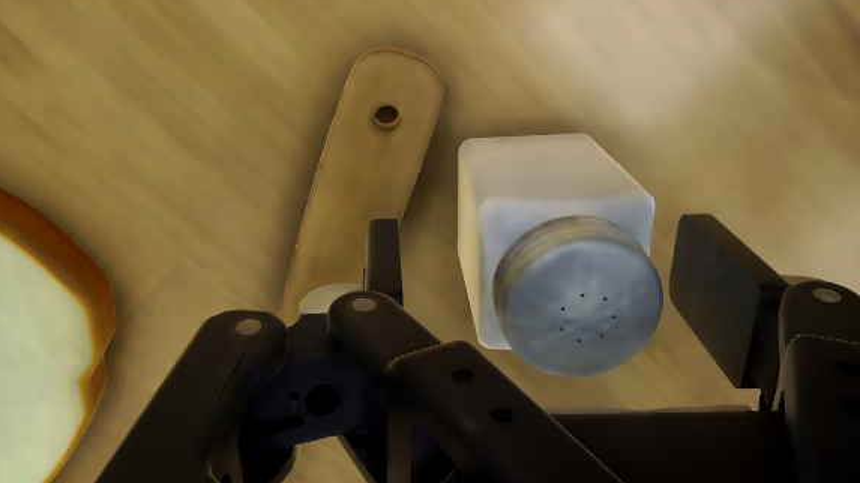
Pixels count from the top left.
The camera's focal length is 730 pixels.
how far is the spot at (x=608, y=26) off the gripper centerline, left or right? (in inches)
0.8 to the right
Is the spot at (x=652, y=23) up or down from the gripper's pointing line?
up
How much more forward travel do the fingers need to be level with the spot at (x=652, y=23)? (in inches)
1.2
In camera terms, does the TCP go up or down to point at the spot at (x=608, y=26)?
up
